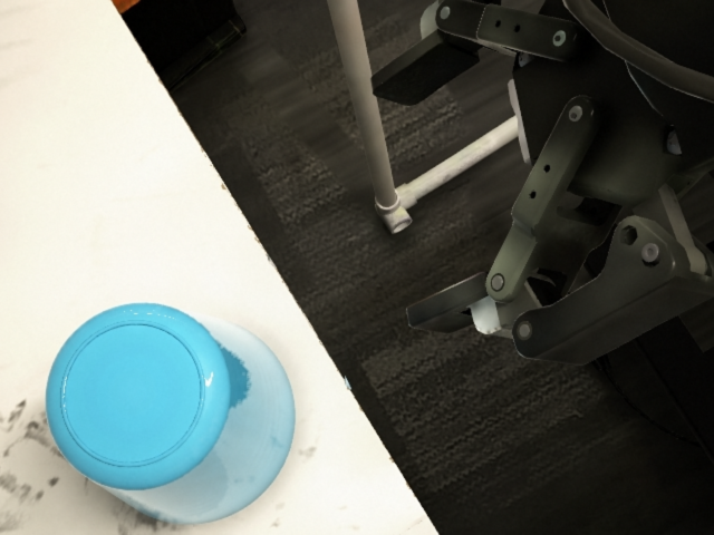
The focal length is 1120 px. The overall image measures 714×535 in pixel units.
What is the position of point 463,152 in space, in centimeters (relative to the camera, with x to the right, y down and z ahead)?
(17.7, -19.2, 186.2)

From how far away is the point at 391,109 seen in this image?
6.311ft

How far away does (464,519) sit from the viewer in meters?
1.760

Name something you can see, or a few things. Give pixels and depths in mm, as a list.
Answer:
- cup [181, 399]: 335 mm

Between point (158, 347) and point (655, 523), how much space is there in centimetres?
154.3

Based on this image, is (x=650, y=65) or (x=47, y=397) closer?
(x=650, y=65)

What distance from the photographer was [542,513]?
5.758 feet

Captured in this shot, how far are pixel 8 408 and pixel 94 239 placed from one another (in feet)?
0.237

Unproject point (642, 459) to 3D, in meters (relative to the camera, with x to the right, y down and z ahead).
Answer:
(0.449, 0.303, 1.764)

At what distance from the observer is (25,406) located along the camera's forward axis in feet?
1.391

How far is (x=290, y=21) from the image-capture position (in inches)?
77.67

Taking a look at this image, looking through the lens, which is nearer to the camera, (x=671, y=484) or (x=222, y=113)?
(x=671, y=484)

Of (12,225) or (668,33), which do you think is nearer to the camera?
(668,33)

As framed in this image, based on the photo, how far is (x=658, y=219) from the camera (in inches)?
12.42

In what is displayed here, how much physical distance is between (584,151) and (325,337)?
5.003ft

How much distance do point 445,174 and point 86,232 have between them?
4.748 ft

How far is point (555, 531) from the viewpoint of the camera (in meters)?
1.748

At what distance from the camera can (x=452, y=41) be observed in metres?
0.388
